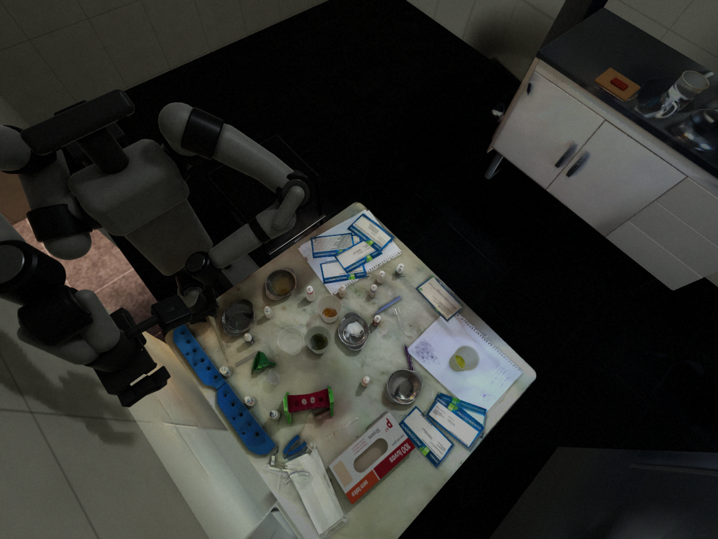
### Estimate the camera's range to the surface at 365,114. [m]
2.56 m

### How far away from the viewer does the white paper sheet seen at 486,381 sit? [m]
1.05 m

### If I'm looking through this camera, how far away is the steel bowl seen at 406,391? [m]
1.02 m

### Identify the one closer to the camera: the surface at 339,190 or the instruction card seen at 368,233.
the instruction card seen at 368,233

